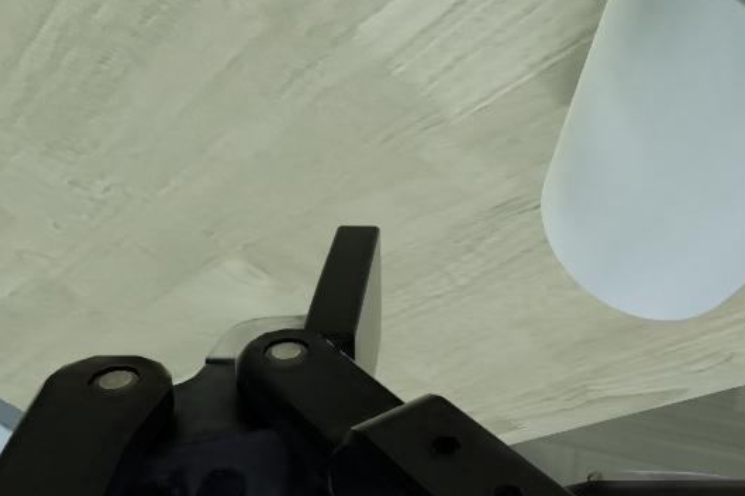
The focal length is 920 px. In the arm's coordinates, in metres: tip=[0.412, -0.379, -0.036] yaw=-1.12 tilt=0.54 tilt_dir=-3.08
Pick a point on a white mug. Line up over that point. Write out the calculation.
White mug: at (680, 119)
Spot straight below the gripper: (646, 64)
Gap right in the picture: about 0.010 m
Gap up in the picture: about -0.007 m
Picture right, in the arm's axes = (cos(yaw), sin(yaw)) = (cos(-1.12), sin(-1.12)) = (0.436, -0.900)
Picture up, in the arm's axes = (-sin(yaw), cos(yaw)) = (0.900, 0.436)
Move = gap right * picture right + gap up * picture up = 0.010 * (0.436, -0.900) + (-0.007) * (0.900, 0.436) = (-0.002, -0.012) m
Goal = tip + move = (0.412, -0.379) + (-0.002, -0.012) = (0.410, -0.391) m
Distance to move = sqrt((-0.002)^2 + (-0.012)^2) = 0.012 m
Lined up to begin with (within 0.02 m)? 0.012 < 0.02, so yes
